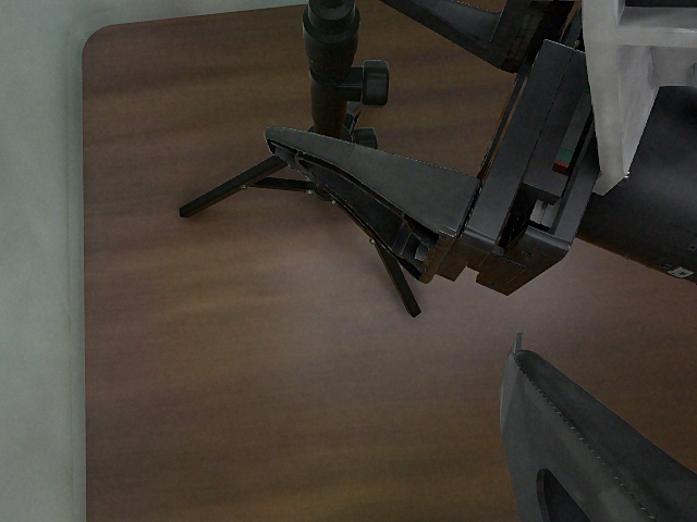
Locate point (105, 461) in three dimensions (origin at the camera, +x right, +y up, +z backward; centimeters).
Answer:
(-14.4, -11.9, -33.3)

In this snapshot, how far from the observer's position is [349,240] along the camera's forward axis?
36.8cm

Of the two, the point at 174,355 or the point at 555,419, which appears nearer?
the point at 555,419

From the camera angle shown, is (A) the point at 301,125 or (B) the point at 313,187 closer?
(B) the point at 313,187

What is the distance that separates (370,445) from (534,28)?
241 mm

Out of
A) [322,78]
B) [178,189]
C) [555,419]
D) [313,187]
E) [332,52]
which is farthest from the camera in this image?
[178,189]

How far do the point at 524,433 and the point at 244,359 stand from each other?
276mm

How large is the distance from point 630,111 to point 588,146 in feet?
0.066

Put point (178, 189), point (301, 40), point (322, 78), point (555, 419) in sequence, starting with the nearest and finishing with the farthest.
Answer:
point (555, 419), point (322, 78), point (178, 189), point (301, 40)

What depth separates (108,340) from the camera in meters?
0.347

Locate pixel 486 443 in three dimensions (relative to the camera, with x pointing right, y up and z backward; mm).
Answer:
(82, -109, -346)

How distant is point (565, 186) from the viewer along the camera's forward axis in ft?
0.544

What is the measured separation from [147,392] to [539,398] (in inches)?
11.98

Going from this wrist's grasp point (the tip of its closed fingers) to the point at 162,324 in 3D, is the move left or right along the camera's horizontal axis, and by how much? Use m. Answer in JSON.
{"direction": "left", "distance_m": 0.096}

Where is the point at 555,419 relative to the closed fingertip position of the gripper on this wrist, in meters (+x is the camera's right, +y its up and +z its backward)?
(0.048, 0.000, 0.020)

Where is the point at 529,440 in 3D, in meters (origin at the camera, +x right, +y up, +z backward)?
(0.027, -0.027, -0.088)

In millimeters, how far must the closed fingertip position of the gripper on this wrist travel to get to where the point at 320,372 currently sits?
255

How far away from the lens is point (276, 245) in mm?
365

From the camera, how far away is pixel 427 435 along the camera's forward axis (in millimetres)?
345

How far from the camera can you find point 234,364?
34.8cm

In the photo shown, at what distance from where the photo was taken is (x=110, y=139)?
0.374 meters

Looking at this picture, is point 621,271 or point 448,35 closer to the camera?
point 448,35

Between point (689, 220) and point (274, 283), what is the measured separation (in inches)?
9.45

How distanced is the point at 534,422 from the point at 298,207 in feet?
0.973

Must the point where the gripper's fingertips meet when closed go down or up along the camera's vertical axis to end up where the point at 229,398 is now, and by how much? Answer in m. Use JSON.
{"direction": "down", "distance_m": 0.062}

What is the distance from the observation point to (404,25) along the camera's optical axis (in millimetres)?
401

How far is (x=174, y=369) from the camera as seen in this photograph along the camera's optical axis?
1.134 feet
